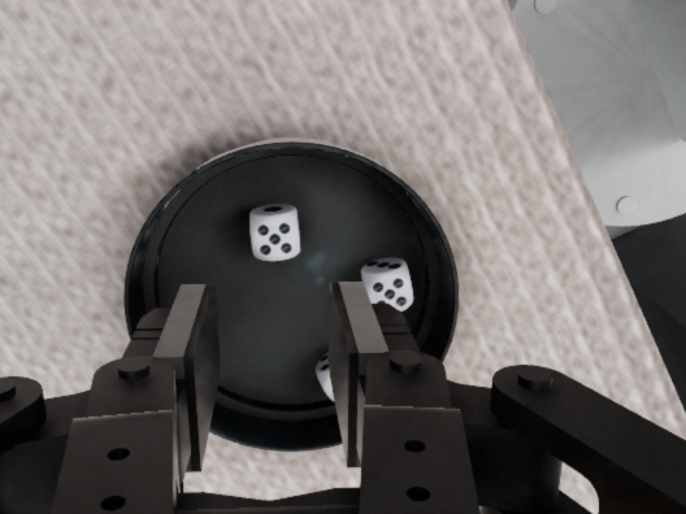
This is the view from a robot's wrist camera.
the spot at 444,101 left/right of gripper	right
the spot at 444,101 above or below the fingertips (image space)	above
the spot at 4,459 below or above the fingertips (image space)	below
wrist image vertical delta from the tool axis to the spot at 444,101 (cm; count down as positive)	-4.1
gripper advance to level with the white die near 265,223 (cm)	3.2
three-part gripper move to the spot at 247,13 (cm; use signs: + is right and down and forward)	-0.5, -6.2, 4.8
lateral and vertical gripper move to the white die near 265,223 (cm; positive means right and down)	-0.2, -1.5
